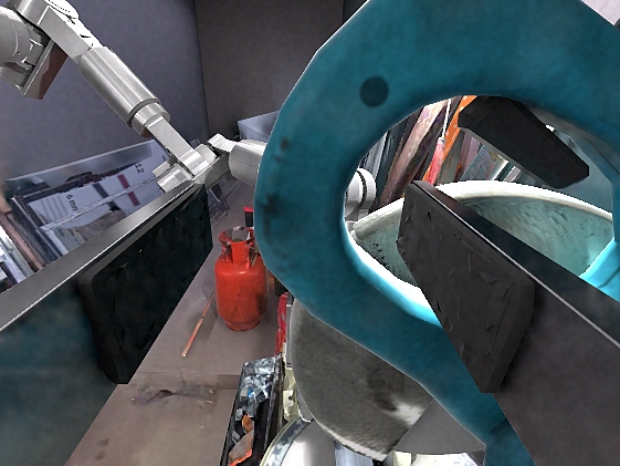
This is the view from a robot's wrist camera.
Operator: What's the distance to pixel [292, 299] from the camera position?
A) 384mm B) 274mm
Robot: A
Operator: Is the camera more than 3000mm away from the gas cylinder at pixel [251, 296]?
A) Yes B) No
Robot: B
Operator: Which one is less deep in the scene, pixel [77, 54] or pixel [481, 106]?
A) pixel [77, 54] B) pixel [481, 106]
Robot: B
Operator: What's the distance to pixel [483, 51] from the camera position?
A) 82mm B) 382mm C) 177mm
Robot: A
